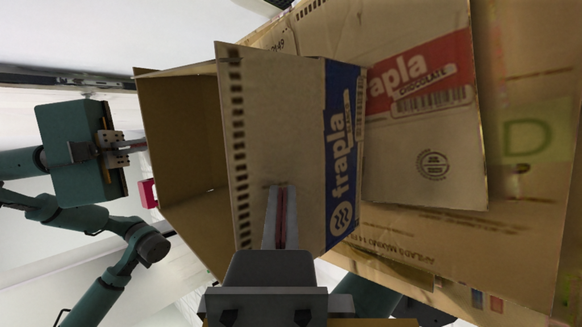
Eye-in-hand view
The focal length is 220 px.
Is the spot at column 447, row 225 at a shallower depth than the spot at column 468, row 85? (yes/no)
No.
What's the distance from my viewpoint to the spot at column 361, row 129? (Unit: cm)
24.8 cm.
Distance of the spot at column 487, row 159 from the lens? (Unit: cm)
20.9 cm.
